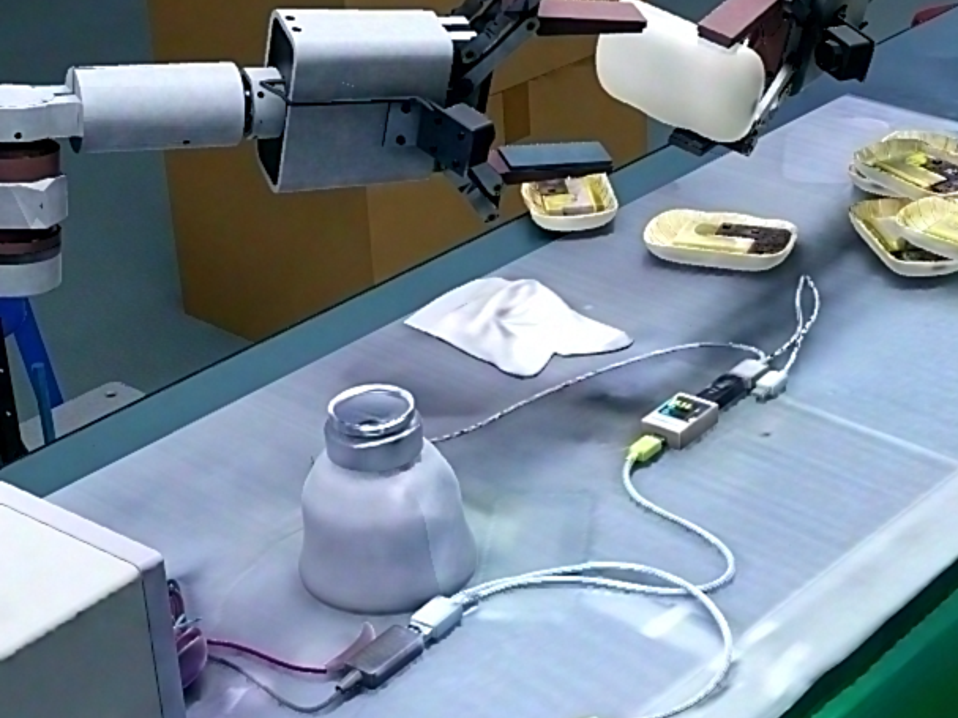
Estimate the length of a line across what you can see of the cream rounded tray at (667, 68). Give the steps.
True size ≈ 9.4 cm
Endpoints: (599, 38), (757, 107)
Apparent size = √((757 − 599)² + (107 − 38)²) = 172 px
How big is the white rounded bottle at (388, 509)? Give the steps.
True size ≈ 11.0 cm
Endpoints: (388, 385), (388, 615)
Apparent size = 615 − 385 = 230 px
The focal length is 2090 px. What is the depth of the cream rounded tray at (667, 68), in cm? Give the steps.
Distance from the camera = focal length × true size / apparent size = 2090 × 9.4 / 172 = 114.2 cm
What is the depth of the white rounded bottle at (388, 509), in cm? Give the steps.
Distance from the camera = focal length × true size / apparent size = 2090 × 11.0 / 230 = 100.0 cm
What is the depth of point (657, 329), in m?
1.272
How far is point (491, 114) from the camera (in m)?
2.794
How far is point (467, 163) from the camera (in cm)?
101.6
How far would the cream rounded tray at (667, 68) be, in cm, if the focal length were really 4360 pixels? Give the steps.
Distance from the camera = focal length × true size / apparent size = 4360 × 9.4 / 172 = 238.3 cm
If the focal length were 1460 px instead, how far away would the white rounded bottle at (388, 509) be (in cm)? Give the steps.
Distance from the camera = focal length × true size / apparent size = 1460 × 11.0 / 230 = 69.8 cm
